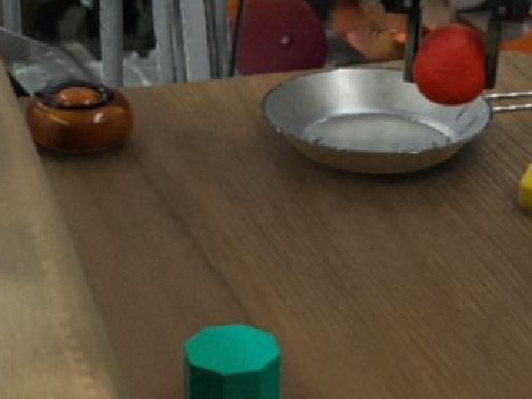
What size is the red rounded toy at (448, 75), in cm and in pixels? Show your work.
Real span ≈ 4.3 cm
Edge pixels: (447, 105), (450, 24)
Span in pixels = sqrt((450 - 447)^2 + (105 - 24)^2) = 81 px
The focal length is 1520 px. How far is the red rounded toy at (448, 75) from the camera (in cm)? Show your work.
Depth = focal length * real span / span in pixels = 1520 * 4.3 / 81 = 80.7 cm
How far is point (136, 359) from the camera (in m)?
0.676
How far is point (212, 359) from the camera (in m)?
0.598
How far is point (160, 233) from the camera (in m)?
0.793
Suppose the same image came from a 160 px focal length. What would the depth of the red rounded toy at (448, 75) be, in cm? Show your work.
Depth = focal length * real span / span in pixels = 160 * 4.3 / 81 = 8.5 cm
